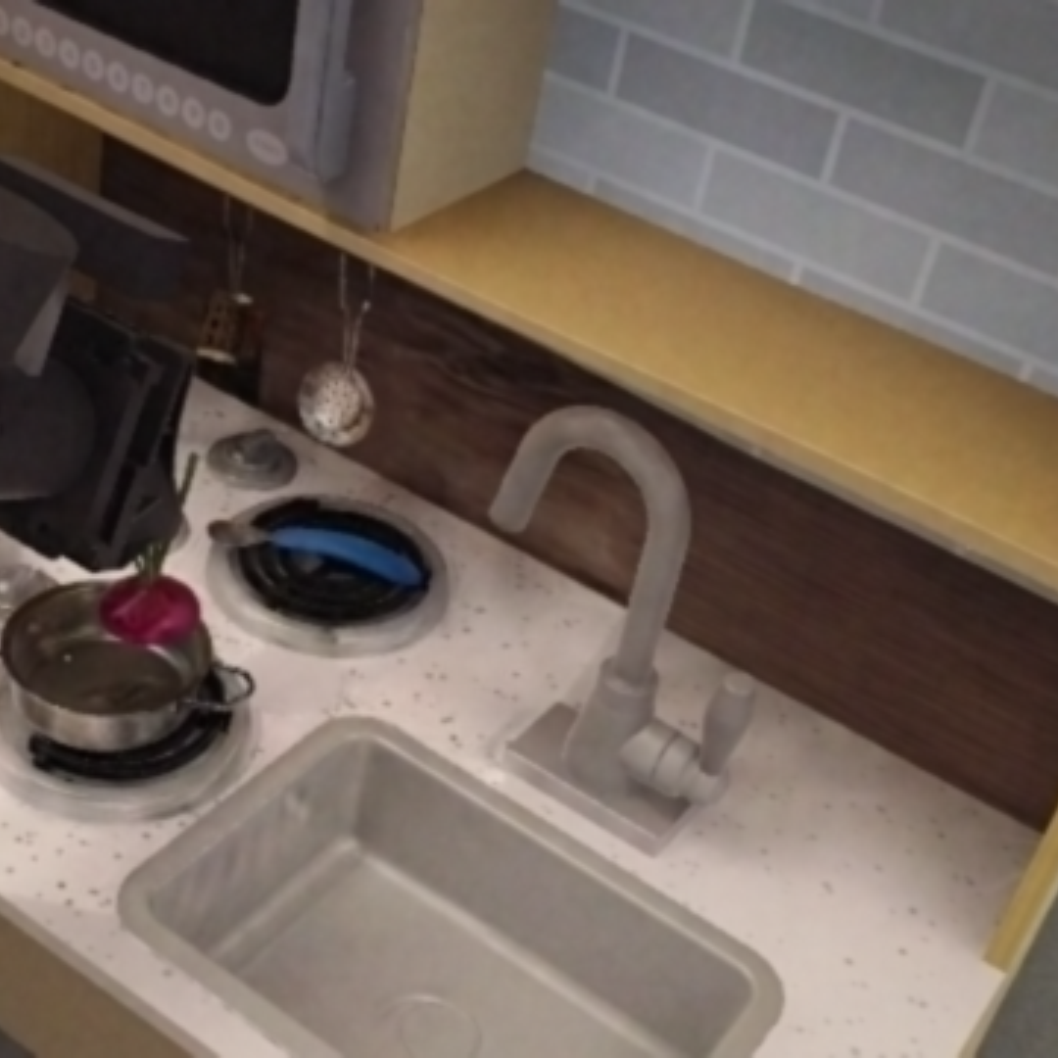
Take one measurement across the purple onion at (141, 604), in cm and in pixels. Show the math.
True size: about 4.4 cm
Edge pixels: (100, 625), (185, 583)
Apparent size = sqrt((185 - 100)^2 + (625 - 583)^2) = 95 px
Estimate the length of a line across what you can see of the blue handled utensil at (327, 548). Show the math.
True size: about 11.7 cm
Edge pixels: (208, 523), (417, 568)
Apparent size = sqrt((417 - 208)^2 + (568 - 523)^2) = 214 px
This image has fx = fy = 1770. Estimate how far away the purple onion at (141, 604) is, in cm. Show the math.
Depth = focal length * true size / apparent size = 1770 * 4.4 / 95 = 82.0 cm
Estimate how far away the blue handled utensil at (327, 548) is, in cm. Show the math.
Depth = focal length * true size / apparent size = 1770 * 11.7 / 214 = 96.8 cm
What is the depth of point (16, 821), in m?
0.808
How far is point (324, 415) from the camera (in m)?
0.997
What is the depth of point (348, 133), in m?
0.781
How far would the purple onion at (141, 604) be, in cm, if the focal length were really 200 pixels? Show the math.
Depth = focal length * true size / apparent size = 200 * 4.4 / 95 = 9.3 cm
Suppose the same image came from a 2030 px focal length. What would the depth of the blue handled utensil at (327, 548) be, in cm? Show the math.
Depth = focal length * true size / apparent size = 2030 * 11.7 / 214 = 111.0 cm
